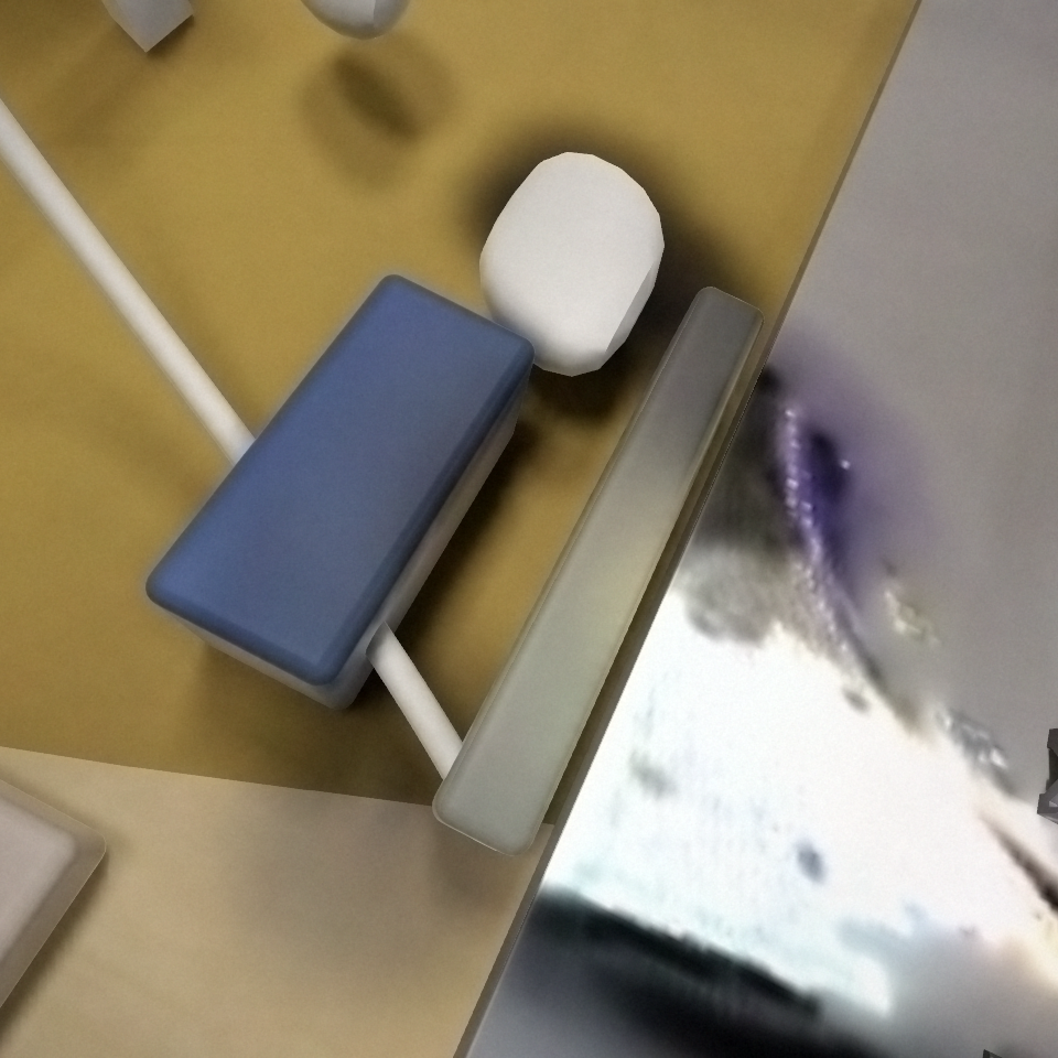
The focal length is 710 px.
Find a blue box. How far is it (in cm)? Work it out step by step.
Position in the image: (358, 466)
Endpoints: (238, 659), (452, 301)
Size in the image = √((452 - 238)² + (659 - 301)²) = 417 px
True size ≈ 8.8 cm
Depth = focal length × true size / size in the image = 710 × 8.8 / 417 = 15.0 cm
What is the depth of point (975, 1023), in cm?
15.1
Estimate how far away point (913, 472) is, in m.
0.202
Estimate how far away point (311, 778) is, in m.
0.161
